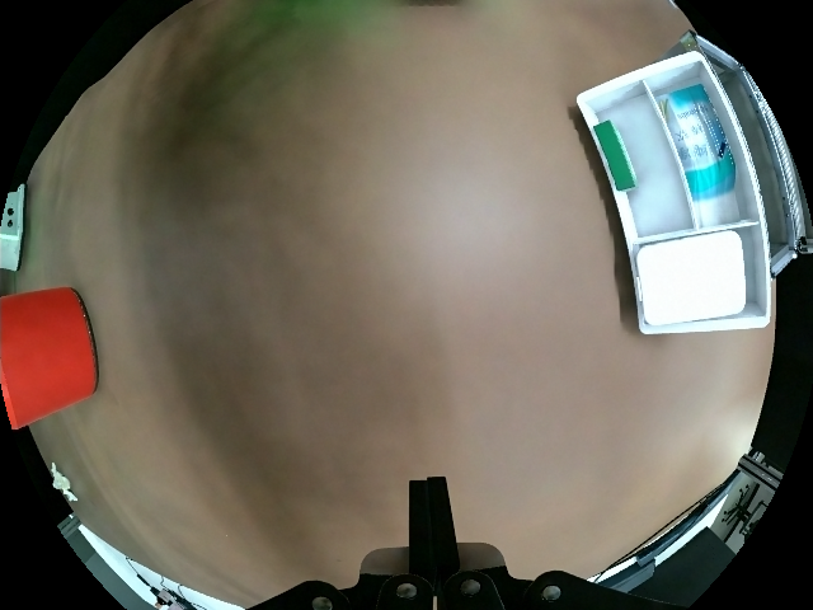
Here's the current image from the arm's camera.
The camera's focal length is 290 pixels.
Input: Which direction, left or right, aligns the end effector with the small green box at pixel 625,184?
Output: Right
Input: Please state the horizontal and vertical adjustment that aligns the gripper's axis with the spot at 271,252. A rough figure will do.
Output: 0.12 metres left; 0.10 metres up
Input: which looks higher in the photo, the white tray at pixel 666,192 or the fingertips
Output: The white tray at pixel 666,192
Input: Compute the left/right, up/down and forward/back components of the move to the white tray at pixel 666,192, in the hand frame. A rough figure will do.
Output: 0.24 metres right; 0.16 metres up; 0.11 metres forward
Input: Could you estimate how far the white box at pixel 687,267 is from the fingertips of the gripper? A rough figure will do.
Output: 0.26 metres
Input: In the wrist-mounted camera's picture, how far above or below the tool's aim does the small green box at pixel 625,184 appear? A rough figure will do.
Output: 0.16 metres up
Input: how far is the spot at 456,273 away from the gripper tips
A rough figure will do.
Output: 0.17 metres
